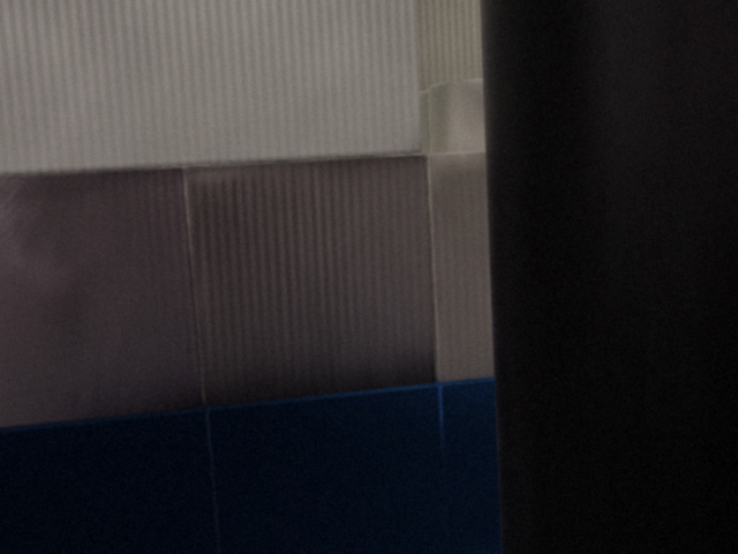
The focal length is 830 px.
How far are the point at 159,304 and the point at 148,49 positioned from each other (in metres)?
0.152

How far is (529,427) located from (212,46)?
1.124 feet

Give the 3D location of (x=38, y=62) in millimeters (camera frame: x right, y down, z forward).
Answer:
(-190, -123, 481)

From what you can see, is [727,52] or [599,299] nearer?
[727,52]

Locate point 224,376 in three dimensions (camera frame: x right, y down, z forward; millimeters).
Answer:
(-91, 63, 523)

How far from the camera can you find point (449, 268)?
538mm

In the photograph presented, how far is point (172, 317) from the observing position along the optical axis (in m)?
0.513

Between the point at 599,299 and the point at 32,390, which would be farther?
the point at 32,390

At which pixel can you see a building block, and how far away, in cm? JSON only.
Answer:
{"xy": [314, 289], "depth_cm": 52.6}

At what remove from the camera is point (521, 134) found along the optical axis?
230 millimetres

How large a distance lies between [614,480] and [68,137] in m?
0.388

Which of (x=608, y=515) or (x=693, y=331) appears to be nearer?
(x=693, y=331)

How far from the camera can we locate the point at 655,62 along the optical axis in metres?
0.193

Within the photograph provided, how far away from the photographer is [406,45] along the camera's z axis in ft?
1.694

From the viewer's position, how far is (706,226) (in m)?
0.191

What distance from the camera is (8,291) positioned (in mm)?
496

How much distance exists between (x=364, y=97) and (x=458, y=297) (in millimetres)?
142

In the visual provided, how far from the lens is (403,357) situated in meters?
0.541
